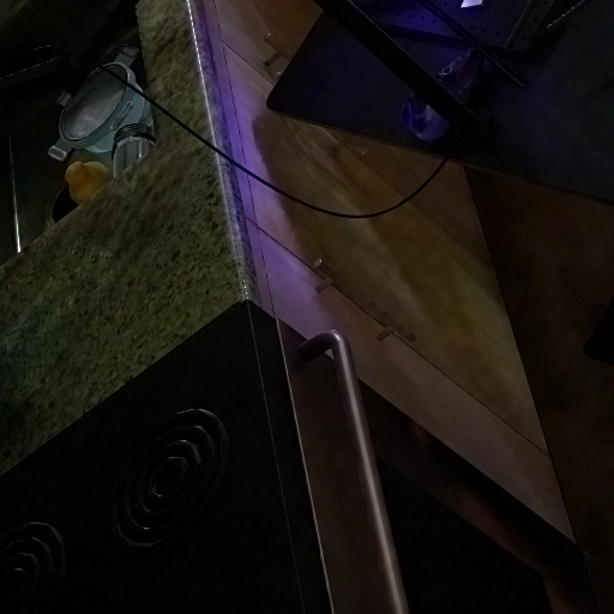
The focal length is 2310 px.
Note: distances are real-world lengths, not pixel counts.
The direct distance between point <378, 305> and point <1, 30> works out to 2.5 feet.
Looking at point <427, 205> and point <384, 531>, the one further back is point <427, 205>.
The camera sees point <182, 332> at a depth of 9.0 feet.
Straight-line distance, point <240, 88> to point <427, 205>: 1.5 feet.
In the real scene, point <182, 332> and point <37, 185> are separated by 2.6 feet, point to point.
